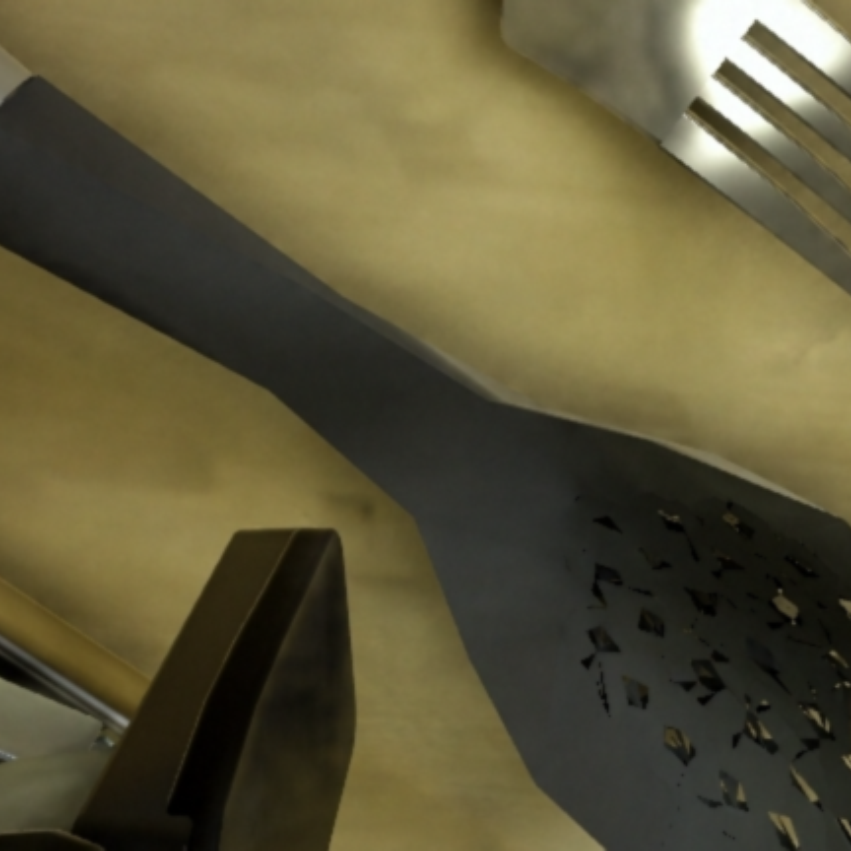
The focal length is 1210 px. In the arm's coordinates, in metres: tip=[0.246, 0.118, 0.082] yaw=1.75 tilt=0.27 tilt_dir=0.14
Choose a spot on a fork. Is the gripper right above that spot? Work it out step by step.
Fork: at (664, 50)
Where the gripper would land: (600, 192)
Offset right in the image ≈ 0.008 m
Offset up in the image ≈ 0.021 m
Image right, in the arm's axes = (cos(yaw), sin(yaw)) = (cos(1.75), sin(1.75)) = (-0.178, 0.984)
Image up, in the arm's axes = (-sin(yaw), cos(yaw)) = (-0.984, -0.178)
Move = offset right × image right + offset up × image up = 0.008 × (-0.178, 0.984) + 0.021 × (-0.984, -0.178) = (-0.022, 0.004) m
New position = tip + move = (0.246, 0.118) + (-0.022, 0.004) = (0.224, 0.122) m
Distance to move = √((-0.022)² + 0.004²) = 0.022 m
Lined up (within 0.02 m)? 0.022 ≥ 0.02, so no
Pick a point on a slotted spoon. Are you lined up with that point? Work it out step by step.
Slotted spoon: at (416, 412)
Where the gripper would land: (600, 192)
Offset right in the image ≈ -0.025 m
Offset up in the image ≈ -0.025 m
Image right, in the arm's axes = (cos(yaw), sin(yaw)) = (cos(1.75), sin(1.75)) = (-0.178, 0.984)
Image up, in the arm's axes = (-sin(yaw), cos(yaw)) = (-0.984, -0.178)
Move = offset right × image right + offset up × image up = -0.025 × (-0.178, 0.984) + (-0.025) × (-0.984, -0.178) = (0.029, -0.020) m
New position = tip + move = (0.246, 0.118) + (0.029, -0.020) = (0.275, 0.098) m
Distance to move = √(0.029² + (-0.020)²) = 0.035 m
Lined up (within 0.02 m)? 0.035 ≥ 0.02, so no
